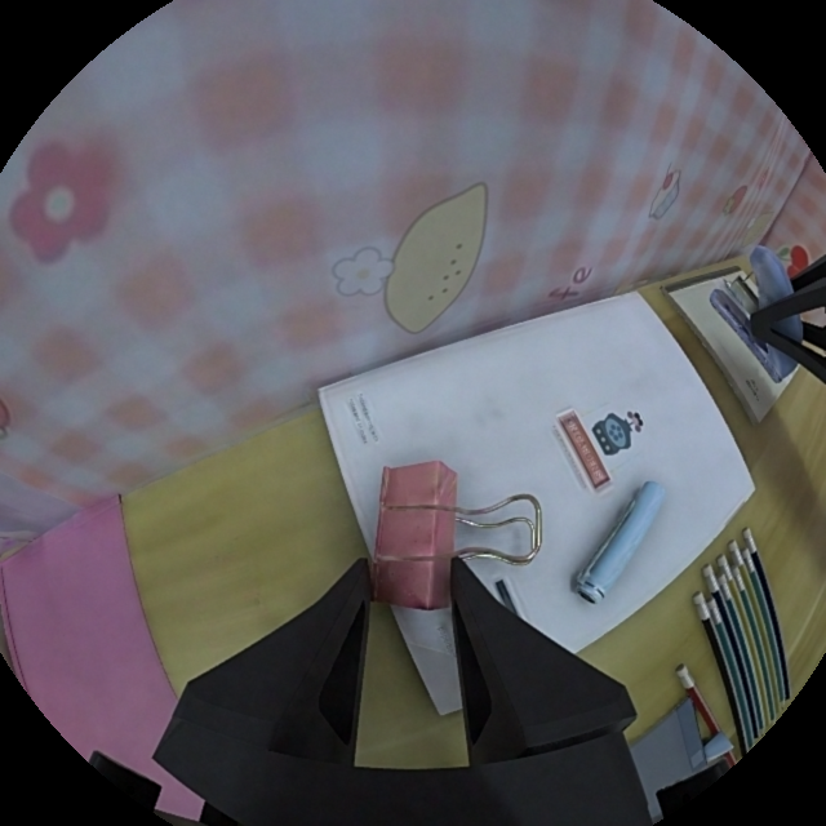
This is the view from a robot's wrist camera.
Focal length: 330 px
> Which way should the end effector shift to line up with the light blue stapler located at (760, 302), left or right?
Right
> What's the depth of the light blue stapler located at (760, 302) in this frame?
4.4 in
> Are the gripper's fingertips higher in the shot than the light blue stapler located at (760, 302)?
No
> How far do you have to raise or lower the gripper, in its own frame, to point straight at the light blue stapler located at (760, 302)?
Up: 4.5 in
